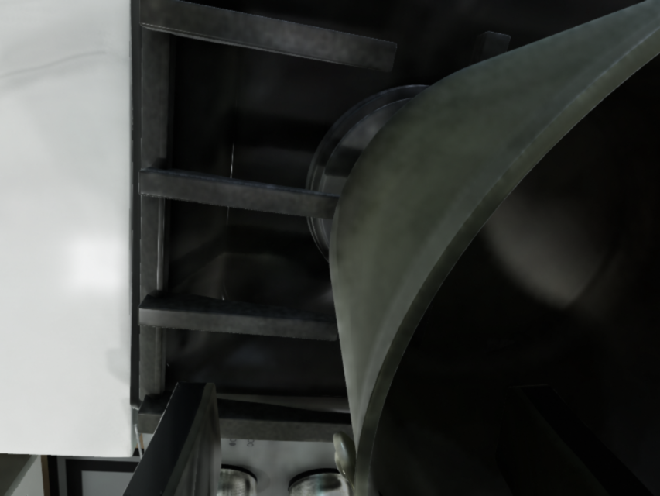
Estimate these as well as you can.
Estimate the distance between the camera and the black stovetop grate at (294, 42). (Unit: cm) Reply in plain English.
The camera depth at the black stovetop grate at (294, 42) is 14.0 centimetres.
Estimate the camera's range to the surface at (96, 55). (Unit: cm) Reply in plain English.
In camera coordinates, the surface at (96, 55) has a depth of 16.0 centimetres.
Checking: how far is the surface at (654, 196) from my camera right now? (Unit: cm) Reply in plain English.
The camera is separated from the surface at (654, 196) by 17.5 centimetres.
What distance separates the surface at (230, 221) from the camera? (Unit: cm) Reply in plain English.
The depth of the surface at (230, 221) is 21.5 centimetres.
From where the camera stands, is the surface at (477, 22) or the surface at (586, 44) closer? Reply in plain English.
Of the surface at (477, 22) and the surface at (586, 44), the shallower in depth is the surface at (586, 44).
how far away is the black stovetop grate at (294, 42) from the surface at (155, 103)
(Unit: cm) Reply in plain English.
The 3D distance between the surface at (155, 103) and the black stovetop grate at (294, 42) comes to 6.0 centimetres.
